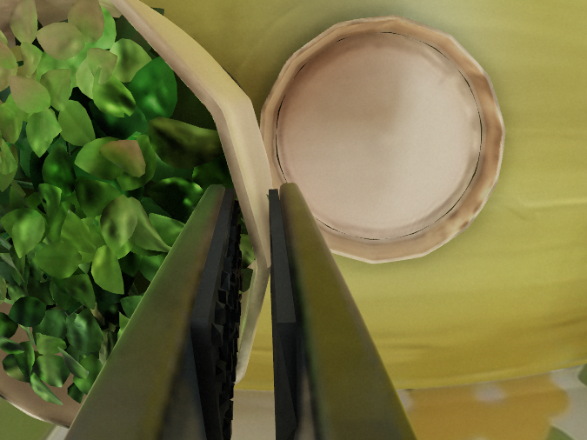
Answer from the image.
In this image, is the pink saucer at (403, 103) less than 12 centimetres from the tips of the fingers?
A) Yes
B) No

B

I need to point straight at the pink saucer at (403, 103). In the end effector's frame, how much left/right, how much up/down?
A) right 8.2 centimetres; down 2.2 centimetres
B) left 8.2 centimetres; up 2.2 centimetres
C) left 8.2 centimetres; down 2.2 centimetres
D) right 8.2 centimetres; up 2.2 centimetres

D

